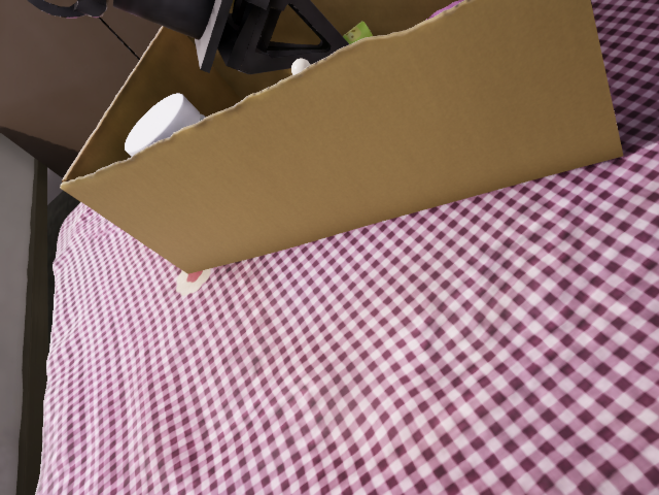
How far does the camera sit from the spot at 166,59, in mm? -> 400 mm
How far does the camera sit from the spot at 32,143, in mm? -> 1639 mm
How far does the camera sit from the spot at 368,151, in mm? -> 240 mm
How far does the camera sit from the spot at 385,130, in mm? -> 227 mm
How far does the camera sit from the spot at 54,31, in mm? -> 1523 mm
